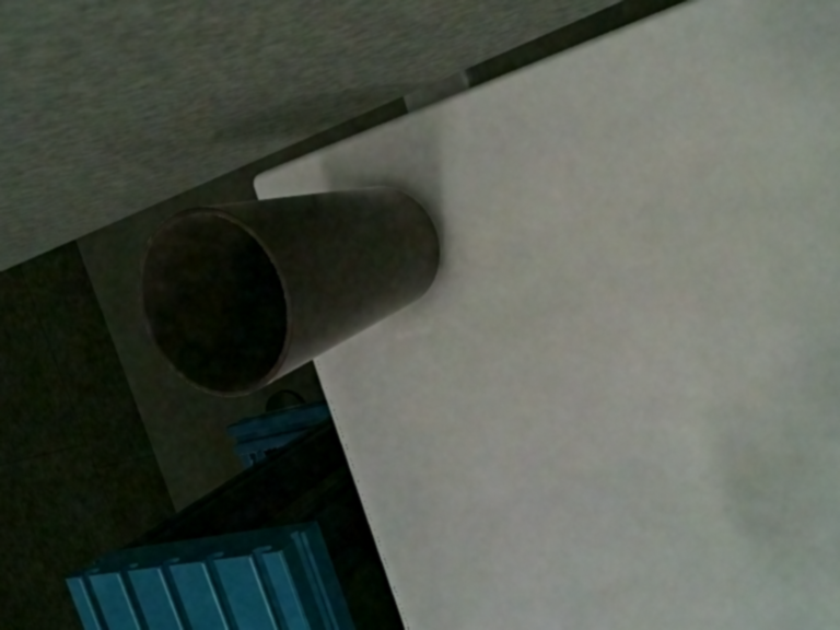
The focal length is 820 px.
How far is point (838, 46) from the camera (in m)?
0.34
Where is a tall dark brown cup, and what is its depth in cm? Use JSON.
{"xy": [210, 277], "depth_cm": 37.7}
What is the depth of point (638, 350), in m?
0.41
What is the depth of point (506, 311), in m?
0.43
